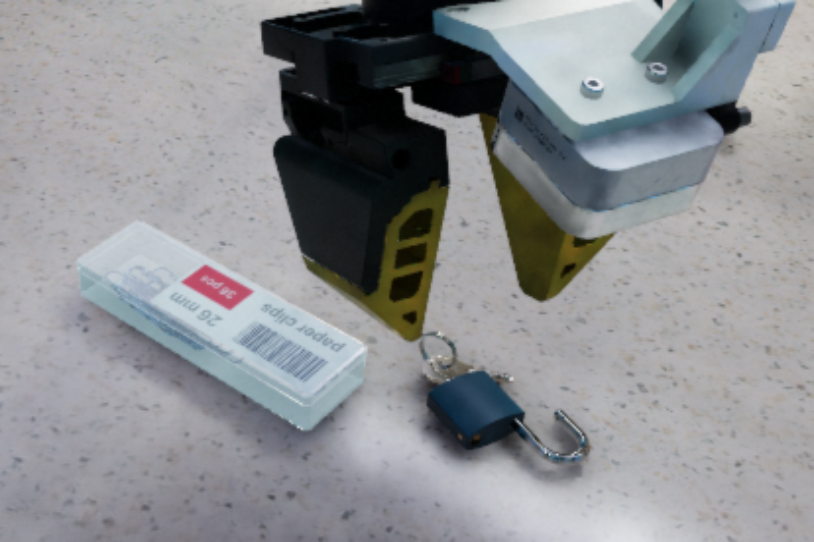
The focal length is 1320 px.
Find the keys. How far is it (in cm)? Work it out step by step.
Position in the image: (435, 366)
Edge pixels: (424, 375), (455, 348)
Apparent size = sqrt((455 - 424)^2 + (375 - 348)^2) = 41 px
Real size ≈ 1.6 cm
Depth = focal length * real size / apparent size = 1320 * 1.6 / 41 = 51.5 cm
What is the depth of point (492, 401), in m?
0.460
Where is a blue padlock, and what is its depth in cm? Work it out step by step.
Position in the image: (474, 397)
Edge pixels: (433, 388), (579, 463)
Apparent size = sqrt((579 - 433)^2 + (463 - 388)^2) = 164 px
Real size ≈ 5.6 cm
Depth = focal length * real size / apparent size = 1320 * 5.6 / 164 = 45.1 cm
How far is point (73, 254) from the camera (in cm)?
53.8
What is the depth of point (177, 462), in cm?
45.1
